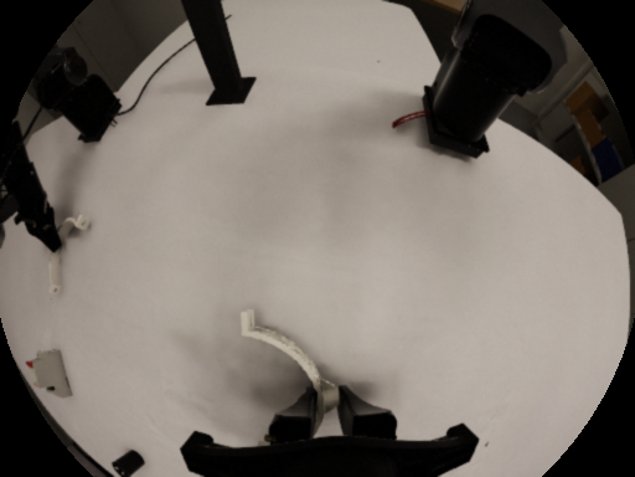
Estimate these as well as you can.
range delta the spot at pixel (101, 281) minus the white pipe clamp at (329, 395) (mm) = 48
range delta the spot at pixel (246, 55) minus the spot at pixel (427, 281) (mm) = 89
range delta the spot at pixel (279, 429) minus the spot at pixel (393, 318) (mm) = -106
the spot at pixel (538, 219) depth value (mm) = 220
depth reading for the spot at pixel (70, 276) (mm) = 186
